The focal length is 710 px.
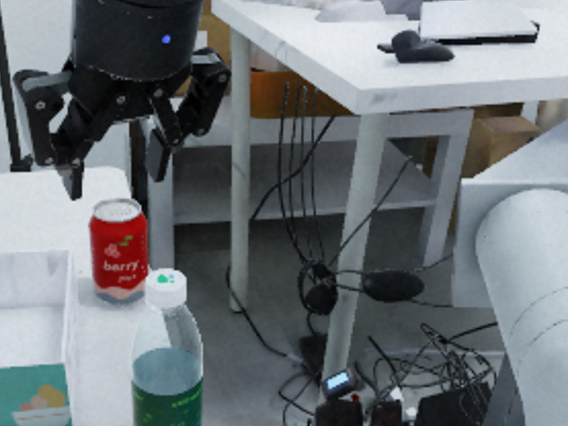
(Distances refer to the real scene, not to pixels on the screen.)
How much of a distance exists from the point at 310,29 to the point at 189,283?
829 millimetres

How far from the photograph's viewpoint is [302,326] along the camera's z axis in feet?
5.495

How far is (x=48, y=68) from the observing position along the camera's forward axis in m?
1.421

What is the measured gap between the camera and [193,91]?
19.75 inches

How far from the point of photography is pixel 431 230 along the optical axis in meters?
1.909

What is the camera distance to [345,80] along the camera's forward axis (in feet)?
3.132

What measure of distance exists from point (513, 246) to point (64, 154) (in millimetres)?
322

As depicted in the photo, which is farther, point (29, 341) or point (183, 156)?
point (183, 156)

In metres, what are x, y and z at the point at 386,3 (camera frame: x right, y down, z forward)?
(0.176, -0.362, 1.260)

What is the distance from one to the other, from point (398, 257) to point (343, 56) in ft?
3.381

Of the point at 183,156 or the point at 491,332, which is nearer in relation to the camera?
the point at 491,332

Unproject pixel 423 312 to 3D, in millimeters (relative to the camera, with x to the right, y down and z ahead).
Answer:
(346, 249, 1768)

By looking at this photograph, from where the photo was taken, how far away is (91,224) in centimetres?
77.2

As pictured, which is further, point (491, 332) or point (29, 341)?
point (491, 332)

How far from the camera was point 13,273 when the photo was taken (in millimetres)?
765

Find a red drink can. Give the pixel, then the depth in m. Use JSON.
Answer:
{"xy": [119, 263], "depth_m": 0.777}

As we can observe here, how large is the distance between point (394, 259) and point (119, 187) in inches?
42.34

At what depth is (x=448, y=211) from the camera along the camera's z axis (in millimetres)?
1896
